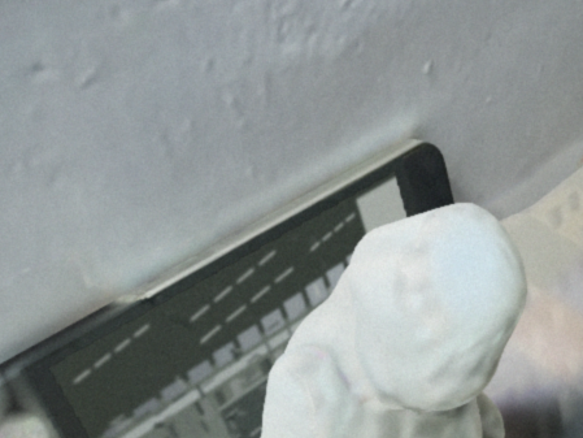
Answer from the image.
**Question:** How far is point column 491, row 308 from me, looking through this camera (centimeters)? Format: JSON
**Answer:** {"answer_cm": 8.5}

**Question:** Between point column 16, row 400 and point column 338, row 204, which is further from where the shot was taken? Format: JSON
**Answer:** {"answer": "point column 338, row 204"}

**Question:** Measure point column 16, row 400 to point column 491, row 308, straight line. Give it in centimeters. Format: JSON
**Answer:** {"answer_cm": 13.3}

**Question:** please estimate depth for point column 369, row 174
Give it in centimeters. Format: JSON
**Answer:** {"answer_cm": 22.2}

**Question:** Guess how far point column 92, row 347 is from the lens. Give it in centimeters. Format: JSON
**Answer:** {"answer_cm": 18.7}

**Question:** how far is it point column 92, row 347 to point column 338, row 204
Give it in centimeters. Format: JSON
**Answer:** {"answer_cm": 7.8}

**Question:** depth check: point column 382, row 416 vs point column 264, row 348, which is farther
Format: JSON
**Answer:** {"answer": "point column 264, row 348"}

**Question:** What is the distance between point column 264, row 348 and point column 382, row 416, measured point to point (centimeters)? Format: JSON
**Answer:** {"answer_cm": 12.0}

